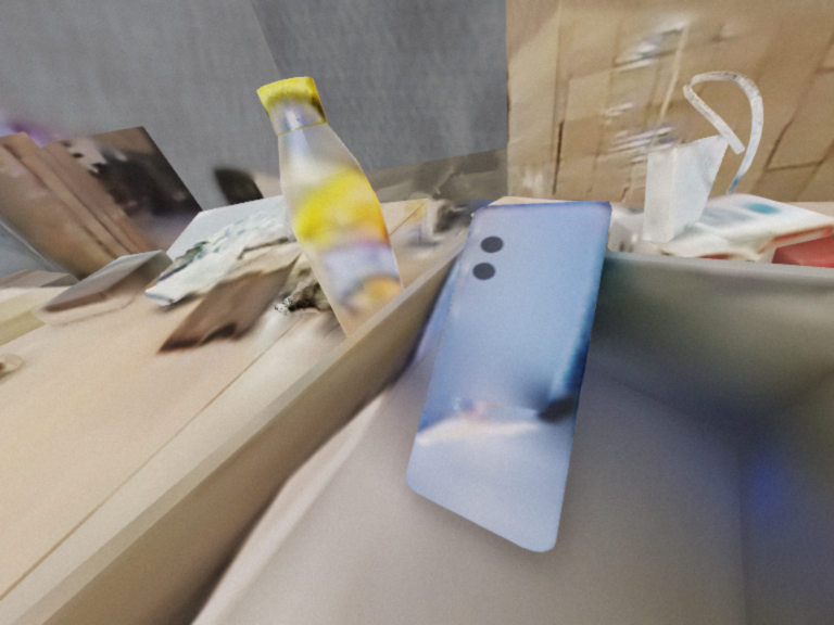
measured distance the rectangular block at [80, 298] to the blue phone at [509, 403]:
26.5 in
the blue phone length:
6.4 in
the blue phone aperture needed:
2.7 in
